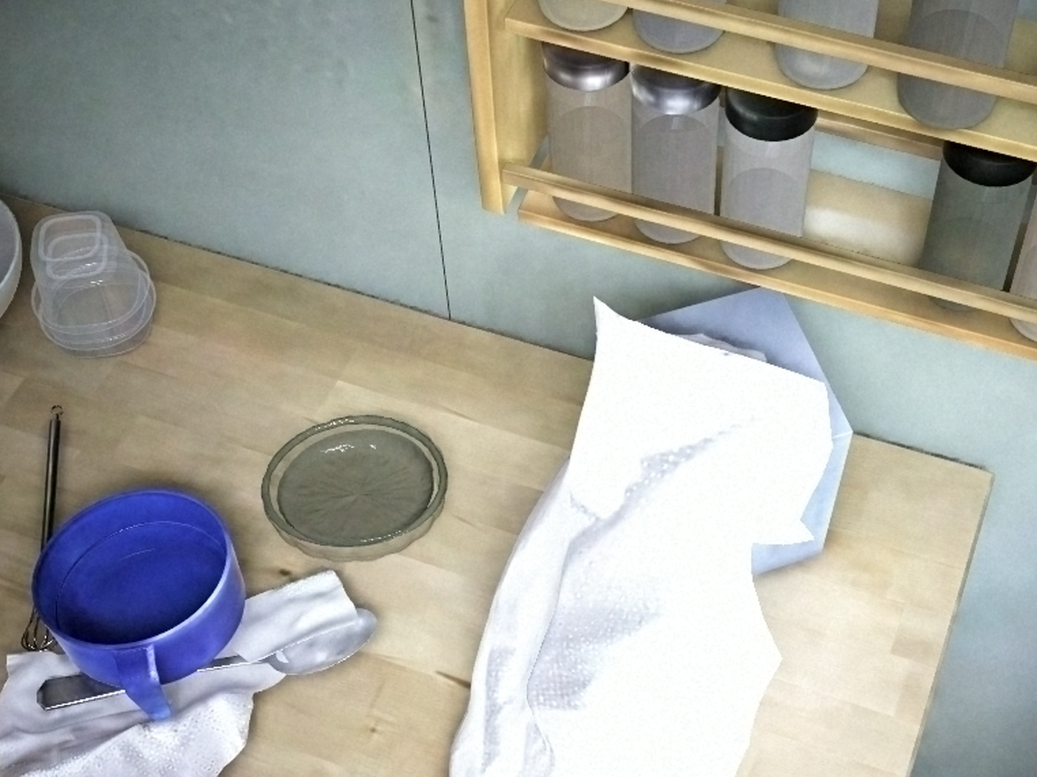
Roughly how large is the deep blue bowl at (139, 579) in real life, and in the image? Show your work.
Physical size ≈ 11.0 cm
Edge pixels: (77, 667), (208, 506)
Apparent size = sqrt((208 - 77)^2 + (667 - 506)^2) = 208 px
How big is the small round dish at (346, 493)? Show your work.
Physical size ≈ 11.0 cm
Edge pixels: (261, 487), (447, 487)
Apparent size = 447 - 261 = 186 px
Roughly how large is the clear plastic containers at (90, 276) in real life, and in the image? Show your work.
Physical size ≈ 8.2 cm
Edge pixels: (88, 211), (92, 341)
Apparent size = sqrt((92 - 88)^2 + (341 - 211)^2) = 130 px
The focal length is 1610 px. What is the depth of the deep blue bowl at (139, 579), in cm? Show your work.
Distance from the camera = focal length * physical size / apparent size = 1610 * 11.0 / 208 = 85.1 cm
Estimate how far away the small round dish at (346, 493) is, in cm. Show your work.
Distance from the camera = focal length * physical size / apparent size = 1610 * 11.0 / 186 = 95.2 cm
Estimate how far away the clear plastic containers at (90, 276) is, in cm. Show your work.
Distance from the camera = focal length * physical size / apparent size = 1610 * 8.2 / 130 = 101.6 cm
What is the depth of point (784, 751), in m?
0.872
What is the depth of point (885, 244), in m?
0.818
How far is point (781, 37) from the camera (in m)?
0.664
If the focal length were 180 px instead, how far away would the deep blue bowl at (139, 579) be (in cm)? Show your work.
Distance from the camera = focal length * physical size / apparent size = 180 * 11.0 / 208 = 9.5 cm
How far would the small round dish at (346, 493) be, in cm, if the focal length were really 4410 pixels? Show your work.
Distance from the camera = focal length * physical size / apparent size = 4410 * 11.0 / 186 = 260.8 cm
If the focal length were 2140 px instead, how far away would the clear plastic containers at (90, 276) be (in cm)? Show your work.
Distance from the camera = focal length * physical size / apparent size = 2140 * 8.2 / 130 = 135.0 cm
